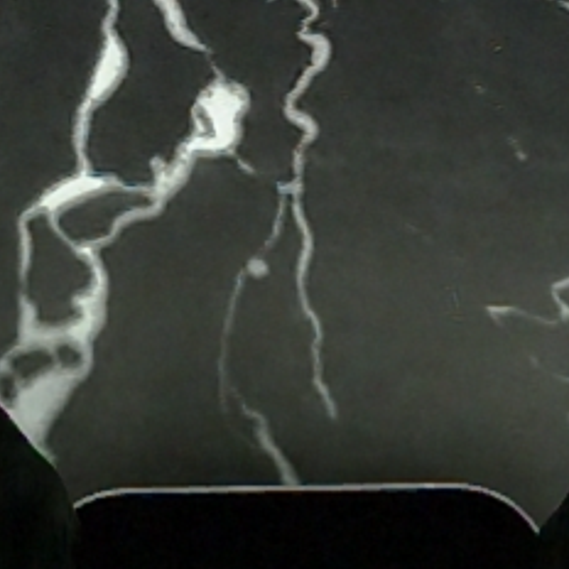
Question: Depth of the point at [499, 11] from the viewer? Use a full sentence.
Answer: In this image, the depth of the point at [499, 11] is roughly 20.6 cm.

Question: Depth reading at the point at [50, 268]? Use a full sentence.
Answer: The z-distance from the camera to the point at [50, 268] is 17.1 cm.

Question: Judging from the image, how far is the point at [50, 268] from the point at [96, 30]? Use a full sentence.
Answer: As the crow flies, the point at [50, 268] to the point at [96, 30] is 6.3 cm.

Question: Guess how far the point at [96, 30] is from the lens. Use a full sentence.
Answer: Measured from the camera, the point at [96, 30] is 20.1 cm away.

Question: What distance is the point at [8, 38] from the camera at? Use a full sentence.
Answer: The distance from the camera to the point at [8, 38] is 19.9 cm.

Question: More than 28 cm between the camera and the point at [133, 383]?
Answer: no

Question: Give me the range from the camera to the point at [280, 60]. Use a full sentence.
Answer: The distance from the camera to the point at [280, 60] is 19.7 cm.

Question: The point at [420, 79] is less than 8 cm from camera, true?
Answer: no

